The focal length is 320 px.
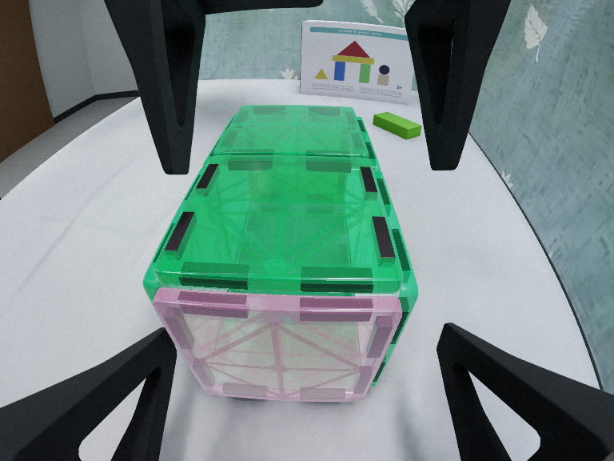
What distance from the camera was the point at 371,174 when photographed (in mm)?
131

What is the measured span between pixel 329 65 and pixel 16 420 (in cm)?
53.7

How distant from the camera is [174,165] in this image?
0.088 meters

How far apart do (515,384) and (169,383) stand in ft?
0.357

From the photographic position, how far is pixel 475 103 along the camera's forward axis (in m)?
0.078

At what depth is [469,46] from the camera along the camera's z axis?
70 millimetres

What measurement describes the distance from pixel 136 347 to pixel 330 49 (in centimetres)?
49.8

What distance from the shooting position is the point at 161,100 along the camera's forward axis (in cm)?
7.6

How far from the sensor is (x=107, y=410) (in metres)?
0.060

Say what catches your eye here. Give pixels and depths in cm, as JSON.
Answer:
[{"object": "green square tile", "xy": [270, 242], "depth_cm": 9.7}, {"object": "white printed box", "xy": [343, 54], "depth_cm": 45.2}, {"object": "pink square tile", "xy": [269, 346], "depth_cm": 9.8}, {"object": "green block", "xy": [399, 122], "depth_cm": 37.7}]

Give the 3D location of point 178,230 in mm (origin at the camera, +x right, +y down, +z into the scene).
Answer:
(-43, 0, 101)

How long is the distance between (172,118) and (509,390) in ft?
0.391

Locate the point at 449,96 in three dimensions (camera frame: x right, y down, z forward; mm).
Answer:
(43, -40, 83)

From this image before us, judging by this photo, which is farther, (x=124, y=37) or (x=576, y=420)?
(x=124, y=37)

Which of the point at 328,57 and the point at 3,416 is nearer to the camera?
the point at 3,416

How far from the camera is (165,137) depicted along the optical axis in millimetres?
81

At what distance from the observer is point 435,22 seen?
0.322 ft
